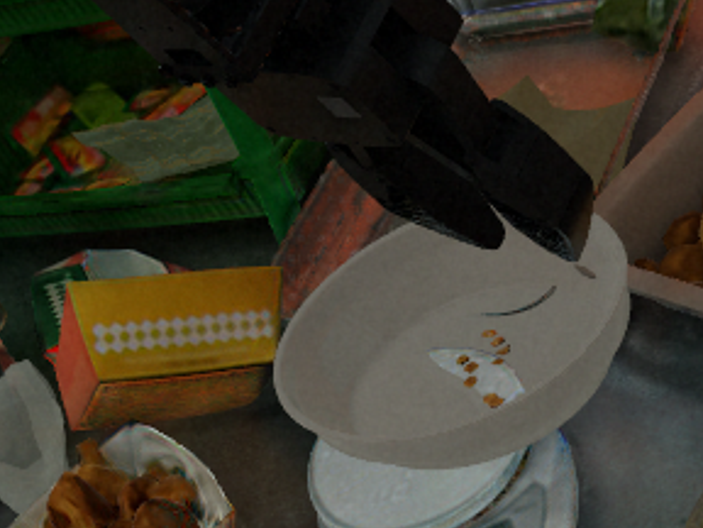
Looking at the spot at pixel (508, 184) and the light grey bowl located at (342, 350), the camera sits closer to the spot at pixel (508, 184).
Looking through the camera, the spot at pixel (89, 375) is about 32.0 inches away.
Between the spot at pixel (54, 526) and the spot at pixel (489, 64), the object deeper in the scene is the spot at pixel (489, 64).
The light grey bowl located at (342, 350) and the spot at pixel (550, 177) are 7.8 inches apart.
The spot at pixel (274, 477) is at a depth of 33.9 inches.
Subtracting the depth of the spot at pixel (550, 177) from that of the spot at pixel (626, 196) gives 6.8 inches.
